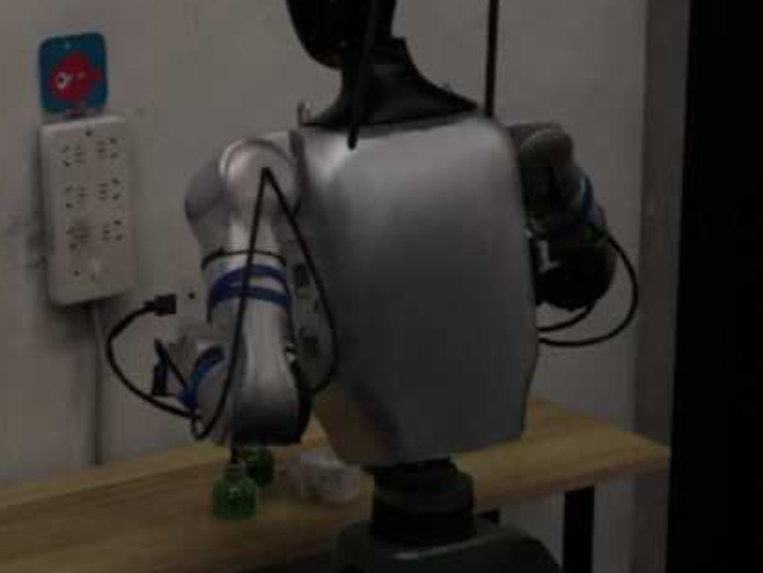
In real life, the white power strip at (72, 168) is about 0.2 m long.
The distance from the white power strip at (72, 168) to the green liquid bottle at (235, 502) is 0.4 m.
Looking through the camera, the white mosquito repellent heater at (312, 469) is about 2.5 m away.
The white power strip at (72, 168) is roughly 0.1 m across.
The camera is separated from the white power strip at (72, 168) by 2.5 m.
